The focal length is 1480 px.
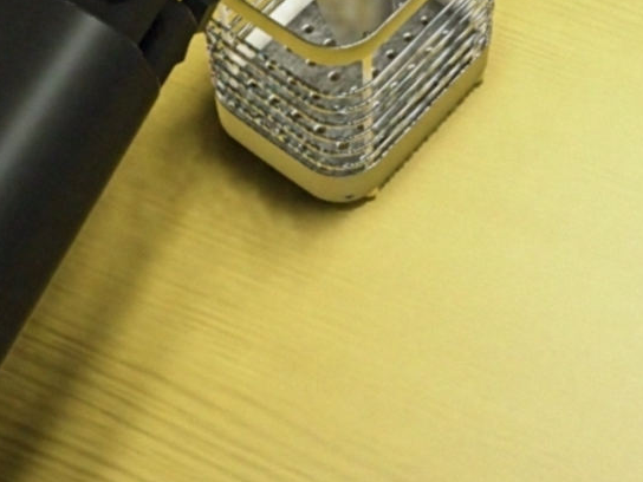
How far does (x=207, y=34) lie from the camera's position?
529 mm

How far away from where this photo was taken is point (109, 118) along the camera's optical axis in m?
0.344

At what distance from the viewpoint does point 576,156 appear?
0.569 meters

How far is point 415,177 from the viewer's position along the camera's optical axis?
56.7 cm

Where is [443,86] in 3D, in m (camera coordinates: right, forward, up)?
(0.047, 0.574, 0.060)

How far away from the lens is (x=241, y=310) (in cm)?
54.4

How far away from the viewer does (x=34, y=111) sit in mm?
333

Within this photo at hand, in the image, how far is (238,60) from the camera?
22.69 inches

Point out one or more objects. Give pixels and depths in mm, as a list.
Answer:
- wire cutlery holder (270, 122): 571 mm

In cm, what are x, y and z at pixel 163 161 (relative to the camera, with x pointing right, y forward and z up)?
(-6.0, 57.4, 3.1)

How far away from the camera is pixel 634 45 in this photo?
0.592 meters
